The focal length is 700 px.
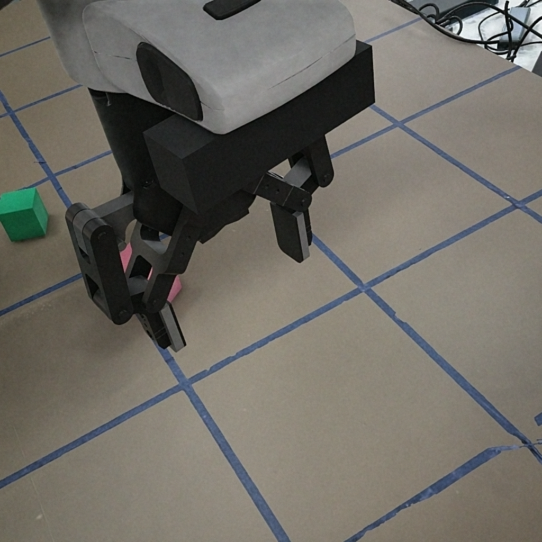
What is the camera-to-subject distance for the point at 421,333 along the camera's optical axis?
773 mm

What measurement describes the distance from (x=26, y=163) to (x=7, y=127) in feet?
0.435

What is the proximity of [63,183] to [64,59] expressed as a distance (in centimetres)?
82.8

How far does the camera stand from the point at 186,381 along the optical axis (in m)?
0.769

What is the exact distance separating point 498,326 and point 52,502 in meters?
0.497

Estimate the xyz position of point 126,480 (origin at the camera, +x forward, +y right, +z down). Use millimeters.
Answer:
(693, -143, 207)

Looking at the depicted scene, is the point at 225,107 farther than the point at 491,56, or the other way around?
the point at 491,56

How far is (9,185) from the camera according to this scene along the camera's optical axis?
1.083m

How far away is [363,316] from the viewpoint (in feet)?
2.630

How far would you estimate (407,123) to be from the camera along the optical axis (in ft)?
3.466

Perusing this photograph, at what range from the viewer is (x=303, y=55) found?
0.765 feet

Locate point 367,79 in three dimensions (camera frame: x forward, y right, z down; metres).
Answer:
(0.275, 0.038, -0.075)

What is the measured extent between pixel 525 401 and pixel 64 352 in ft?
1.678

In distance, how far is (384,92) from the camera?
112.6cm

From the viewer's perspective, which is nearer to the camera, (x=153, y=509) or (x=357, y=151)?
(x=153, y=509)

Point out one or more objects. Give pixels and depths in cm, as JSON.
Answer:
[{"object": "green cube", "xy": [23, 217], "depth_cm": 95.7}, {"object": "black wires", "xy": [494, 41], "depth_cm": 118.3}]

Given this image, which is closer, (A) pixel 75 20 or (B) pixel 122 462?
(A) pixel 75 20

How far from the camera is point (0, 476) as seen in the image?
716 mm
